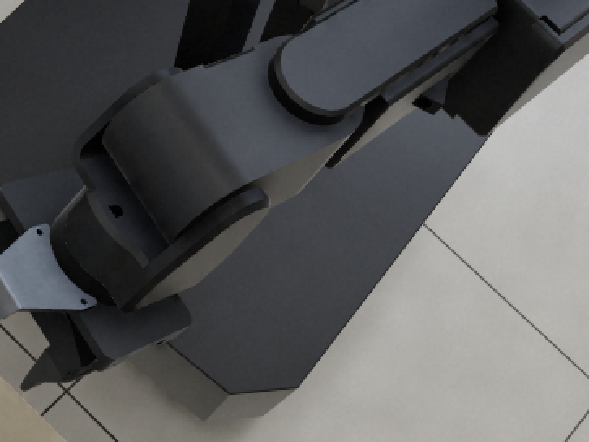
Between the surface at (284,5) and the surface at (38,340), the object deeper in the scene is the surface at (38,340).
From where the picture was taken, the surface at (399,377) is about 1.5 metres away.
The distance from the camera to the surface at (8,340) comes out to 1.4 metres.
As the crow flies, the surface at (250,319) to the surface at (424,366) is 0.4 metres.
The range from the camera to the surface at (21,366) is 1.4 metres.
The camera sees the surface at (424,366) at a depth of 1.5 metres.
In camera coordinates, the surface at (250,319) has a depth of 1.2 metres.
